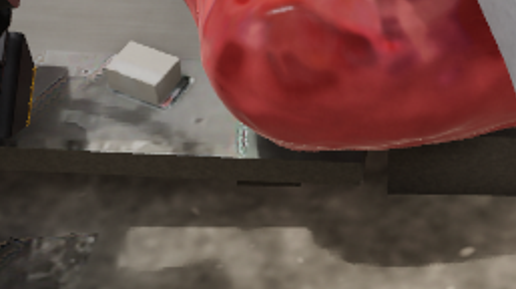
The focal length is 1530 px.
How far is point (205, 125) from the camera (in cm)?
91.5
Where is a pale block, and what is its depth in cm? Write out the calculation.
Position in the image: (135, 73)
Opposite edges: (112, 61), (176, 84)
Size in the image = sqrt((176 - 112)^2 + (84 - 61)^2) = 68 px
True size: about 4.0 cm
Distance = focal length * true size / size in the image = 1530 * 4.0 / 68 = 90.0 cm
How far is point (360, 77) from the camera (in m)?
0.83
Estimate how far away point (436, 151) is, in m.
0.93
